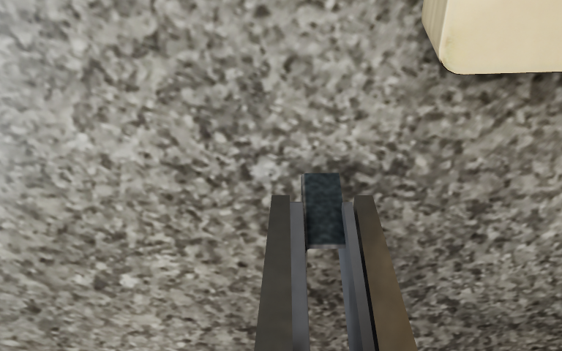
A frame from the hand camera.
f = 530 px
**In terms of distance to the camera, which is greater: the spot at pixel (416, 151) or the spot at pixel (529, 276)?**
The spot at pixel (529, 276).

**Where along the depth axis is the spot at pixel (515, 95), counting from the camera?**
15.0 cm.

**For this image, determine the depth of the spot at pixel (391, 93).**
14.9 cm.

**Checking: how far is the spot at pixel (108, 246) from the spot at pixel (315, 215)?**
10.2 cm.

**If I'm looking through this camera, how far away is the spot at pixel (509, 163)?**
16.6 cm.

**Looking at this photo, what's the depth of the spot at pixel (108, 246)?**
19.2 cm.

